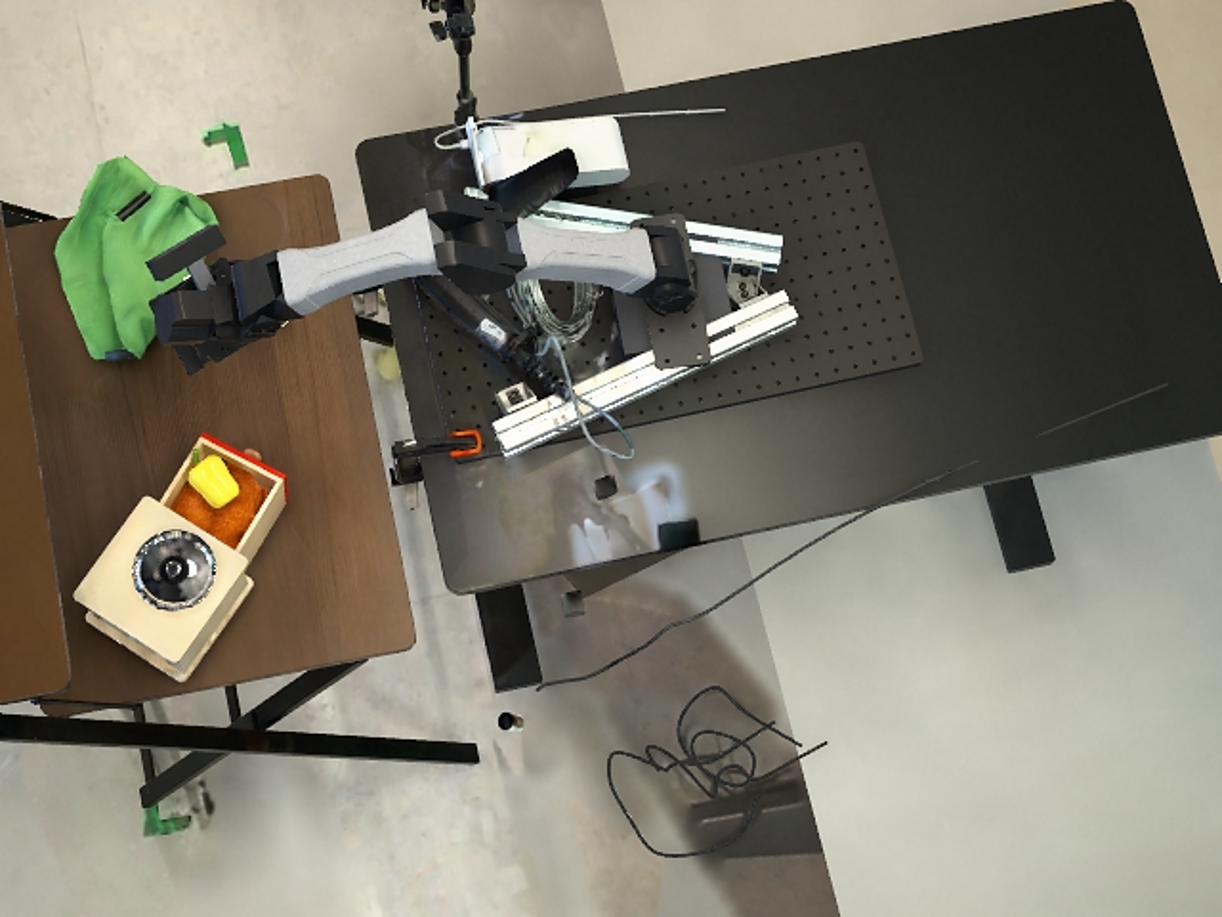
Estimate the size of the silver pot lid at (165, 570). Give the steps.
Actual size ≈ 9.9 cm
Opposite edges: (132, 570), (217, 570)
Size in the image = 217 − 132 = 85 px
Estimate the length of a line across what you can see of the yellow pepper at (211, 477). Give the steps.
Actual size ≈ 6.8 cm
Opposite edges: (193, 458), (232, 498)
Size in the image = √((232 − 193)² + (498 − 458)²) = 56 px
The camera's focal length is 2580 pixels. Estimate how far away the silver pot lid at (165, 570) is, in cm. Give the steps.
Depth = focal length × actual size ÷ size in the image = 2580 × 9.9 ÷ 85 = 300.5 cm
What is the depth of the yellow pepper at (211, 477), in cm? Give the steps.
Depth = focal length × actual size ÷ size in the image = 2580 × 6.8 ÷ 56 = 313.3 cm
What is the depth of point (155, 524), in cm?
303.4
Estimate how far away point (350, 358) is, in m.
3.220
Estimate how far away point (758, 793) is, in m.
3.809
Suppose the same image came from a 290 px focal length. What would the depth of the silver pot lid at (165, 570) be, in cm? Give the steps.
Depth = focal length × actual size ÷ size in the image = 290 × 9.9 ÷ 85 = 33.8 cm
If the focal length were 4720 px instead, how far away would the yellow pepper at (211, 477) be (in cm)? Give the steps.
Depth = focal length × actual size ÷ size in the image = 4720 × 6.8 ÷ 56 = 573.1 cm
